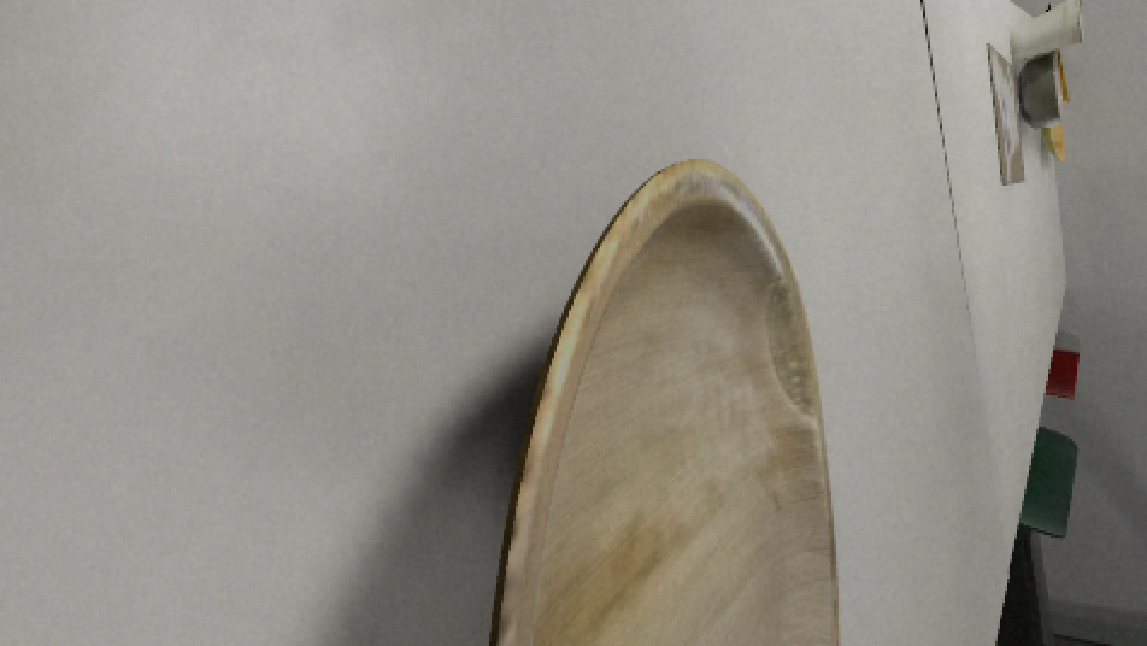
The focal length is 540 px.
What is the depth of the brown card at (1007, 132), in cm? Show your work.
Physical size ~ 21.0 cm
Opposite edges: (999, 53), (1013, 182)
Size in the image = sqrt((1013 - 999)**2 + (182 - 53)**2) = 130 px
Depth = focal length * physical size / size in the image = 540 * 21.0 / 130 = 87.2 cm
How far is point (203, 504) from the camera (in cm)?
10.2
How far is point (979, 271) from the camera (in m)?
0.667
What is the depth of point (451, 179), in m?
0.145
